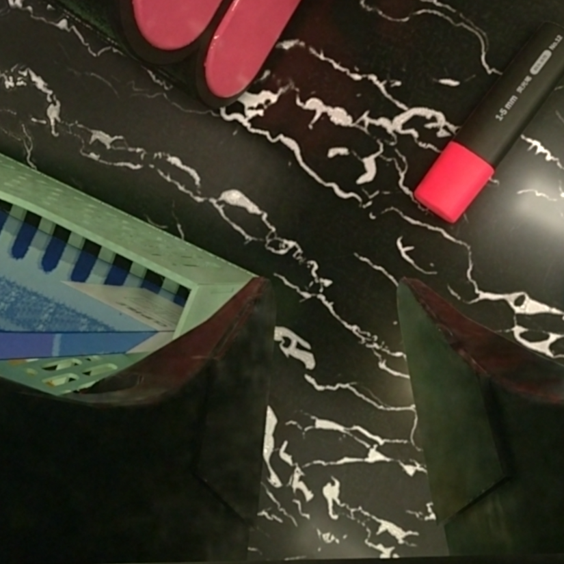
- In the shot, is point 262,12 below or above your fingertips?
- above
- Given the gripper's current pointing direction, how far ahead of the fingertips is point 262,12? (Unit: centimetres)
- about 18.1 cm
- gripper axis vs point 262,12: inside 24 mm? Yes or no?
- no
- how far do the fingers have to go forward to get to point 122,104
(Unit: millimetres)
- about 194 mm
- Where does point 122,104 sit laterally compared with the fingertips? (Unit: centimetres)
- left 12.3 cm
